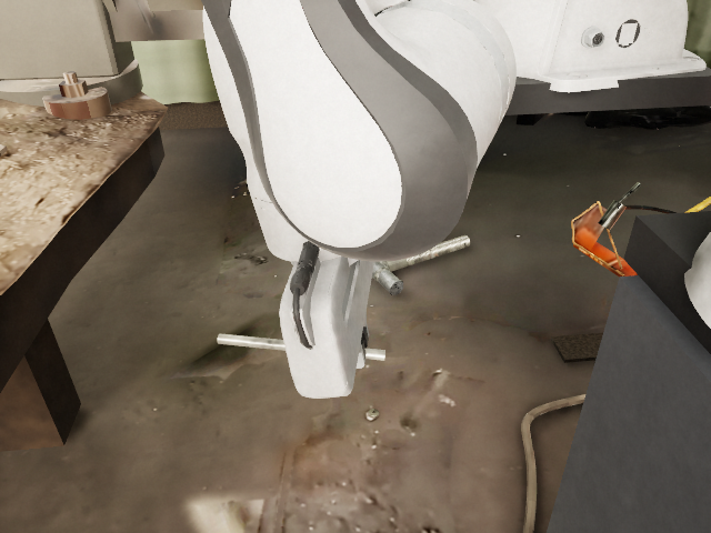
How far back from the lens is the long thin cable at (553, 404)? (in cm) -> 73.3 centimeters
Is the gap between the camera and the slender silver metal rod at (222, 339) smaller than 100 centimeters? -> Yes
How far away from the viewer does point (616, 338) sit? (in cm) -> 29.7 centimeters
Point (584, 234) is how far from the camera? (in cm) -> 79.2 centimeters
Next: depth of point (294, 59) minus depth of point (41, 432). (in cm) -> -46.8 centimeters
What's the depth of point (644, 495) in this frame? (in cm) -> 28.0 centimeters
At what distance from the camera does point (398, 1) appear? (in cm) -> 29.8 centimeters
